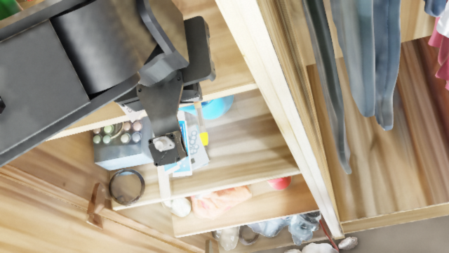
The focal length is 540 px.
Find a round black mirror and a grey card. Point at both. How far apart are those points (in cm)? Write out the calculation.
Round black mirror: at (131, 185), depth: about 103.7 cm
Grey card: at (195, 147), depth: about 103.1 cm
Offset across the image: about 14.3 cm
Depth offset = 103.7 - 103.1 = 0.6 cm
Total distance = sqrt(offset across the image^2 + depth offset^2) = sqrt(14.3^2 + 0.6^2) = 14.3 cm
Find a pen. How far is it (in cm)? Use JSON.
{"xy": [200, 123], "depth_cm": 58.7}
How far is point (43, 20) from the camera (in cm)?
34.4
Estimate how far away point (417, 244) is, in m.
1.691
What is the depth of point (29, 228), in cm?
76.6
